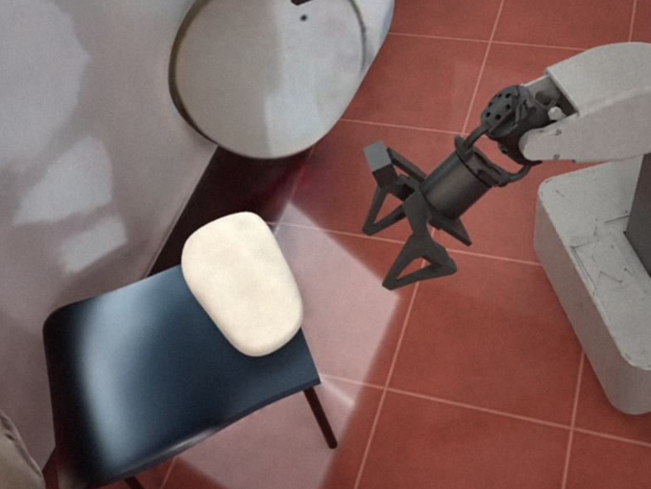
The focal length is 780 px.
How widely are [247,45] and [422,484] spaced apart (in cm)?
123.3

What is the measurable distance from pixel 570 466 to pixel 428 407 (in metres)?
0.315

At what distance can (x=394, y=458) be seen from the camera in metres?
1.639

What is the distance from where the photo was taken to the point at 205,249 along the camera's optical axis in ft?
4.981

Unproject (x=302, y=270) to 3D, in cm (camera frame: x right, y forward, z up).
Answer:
(-5.8, 197.9, -6.6)

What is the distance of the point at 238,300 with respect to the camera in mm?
1437

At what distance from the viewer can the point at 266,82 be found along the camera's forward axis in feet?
7.093

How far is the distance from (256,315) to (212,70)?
2.866ft

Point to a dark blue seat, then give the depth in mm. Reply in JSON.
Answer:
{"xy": [112, 389], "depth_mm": 1430}

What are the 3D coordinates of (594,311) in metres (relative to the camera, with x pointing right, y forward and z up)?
(0.527, 1.518, -0.132)

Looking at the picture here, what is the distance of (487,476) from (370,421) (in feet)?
0.898

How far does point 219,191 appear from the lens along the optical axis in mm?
2193

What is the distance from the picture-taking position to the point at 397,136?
7.270 ft

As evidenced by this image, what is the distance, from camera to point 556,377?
1.691 metres

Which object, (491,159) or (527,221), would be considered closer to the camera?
(527,221)

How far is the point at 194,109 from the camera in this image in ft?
6.542

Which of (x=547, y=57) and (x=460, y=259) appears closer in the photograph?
(x=460, y=259)

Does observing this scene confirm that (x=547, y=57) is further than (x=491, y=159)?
Yes
